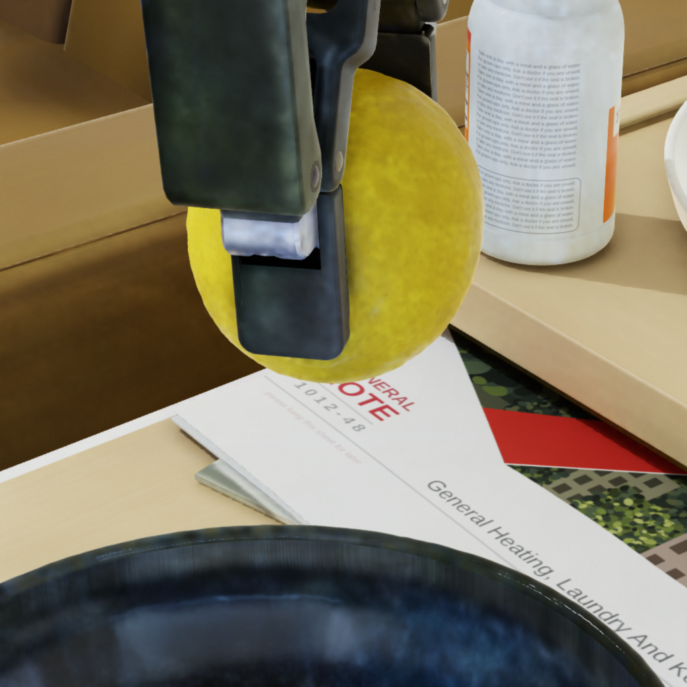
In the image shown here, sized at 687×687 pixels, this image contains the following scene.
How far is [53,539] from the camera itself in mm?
670

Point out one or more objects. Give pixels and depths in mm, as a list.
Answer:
- booklet (229, 486): 689 mm

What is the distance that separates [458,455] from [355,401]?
1.76 inches

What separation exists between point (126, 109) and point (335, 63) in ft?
3.613

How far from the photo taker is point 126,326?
0.848m

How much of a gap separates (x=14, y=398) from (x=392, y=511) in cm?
20.8

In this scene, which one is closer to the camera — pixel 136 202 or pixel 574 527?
pixel 574 527

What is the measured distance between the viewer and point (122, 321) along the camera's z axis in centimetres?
84.6

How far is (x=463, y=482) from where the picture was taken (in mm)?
686

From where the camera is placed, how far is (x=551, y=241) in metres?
0.731

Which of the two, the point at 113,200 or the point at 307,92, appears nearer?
the point at 307,92

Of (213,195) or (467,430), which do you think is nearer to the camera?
(213,195)

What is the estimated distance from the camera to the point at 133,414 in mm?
868

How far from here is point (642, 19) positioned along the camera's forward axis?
1022 millimetres

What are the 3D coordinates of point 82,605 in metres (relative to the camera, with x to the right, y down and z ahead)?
(-0.063, 0.063, 0.555)

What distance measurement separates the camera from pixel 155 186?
0.864 meters

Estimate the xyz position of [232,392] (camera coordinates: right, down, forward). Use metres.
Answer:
(-0.035, 0.016, 0.732)

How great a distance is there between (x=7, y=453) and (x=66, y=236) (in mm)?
82
